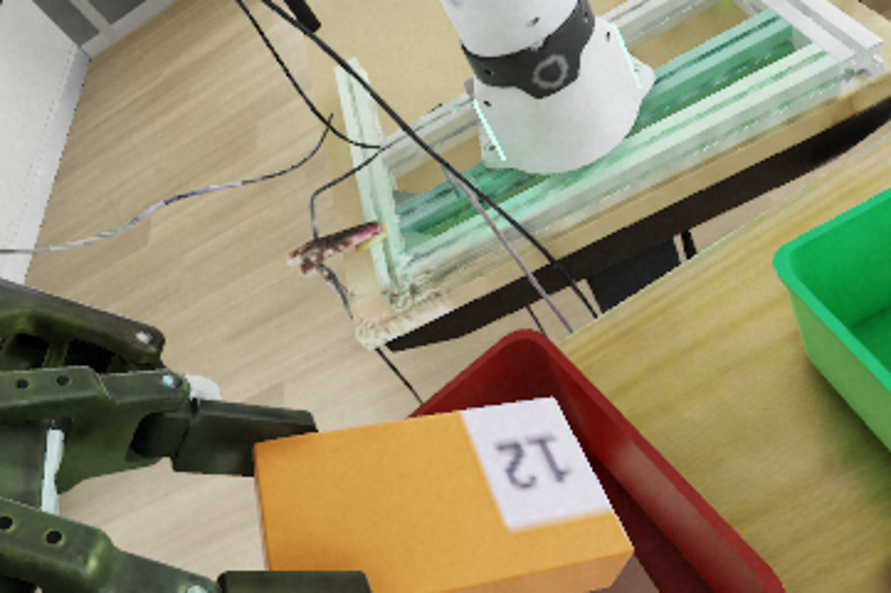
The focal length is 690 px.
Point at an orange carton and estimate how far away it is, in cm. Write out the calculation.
Pixel: (524, 478)
Opposite edges: (261, 551), (604, 494)
Span in the image = √((604 - 261)² + (551 - 494)²) = 348 px
Real span ≈ 9.6 cm
Depth = focal length · real span / span in the image = 690 · 9.6 / 348 = 19.0 cm
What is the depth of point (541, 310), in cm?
155.5
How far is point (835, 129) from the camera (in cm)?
67.0
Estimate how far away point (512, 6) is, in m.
0.561
